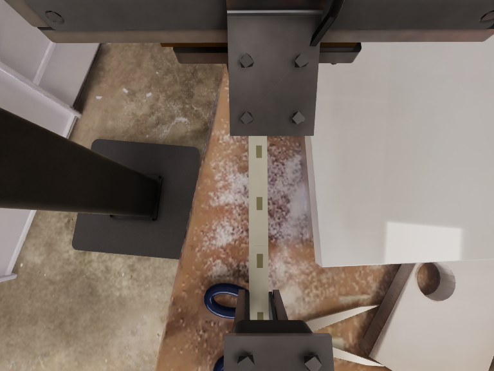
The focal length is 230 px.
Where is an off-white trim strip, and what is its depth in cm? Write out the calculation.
Location: (256, 240)
Opposite edges: (249, 228), (268, 227)
Span in pixels = sqrt((268 - 249)^2 + (228 - 227)^2) = 19 px
True span ≈ 1.3 cm
Distance from the camera = focal length * true span / span in pixels = 230 * 1.3 / 19 = 15.7 cm
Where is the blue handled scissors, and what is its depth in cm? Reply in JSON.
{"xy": [220, 288], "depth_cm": 21.8}
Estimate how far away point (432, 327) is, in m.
0.206
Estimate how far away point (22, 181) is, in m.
0.404
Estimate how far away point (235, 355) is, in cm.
5.7
